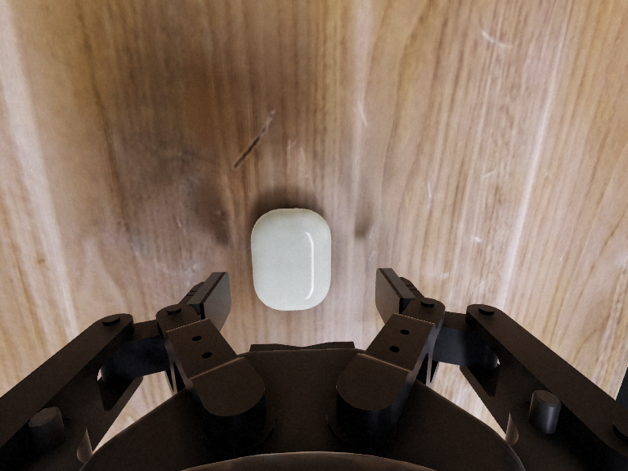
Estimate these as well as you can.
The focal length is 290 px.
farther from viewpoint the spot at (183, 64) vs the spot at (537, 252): spot at (537, 252)
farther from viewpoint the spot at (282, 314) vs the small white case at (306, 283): spot at (282, 314)
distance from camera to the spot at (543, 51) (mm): 160
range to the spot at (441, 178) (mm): 175
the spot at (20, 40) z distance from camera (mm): 145
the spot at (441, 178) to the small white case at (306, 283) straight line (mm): 101
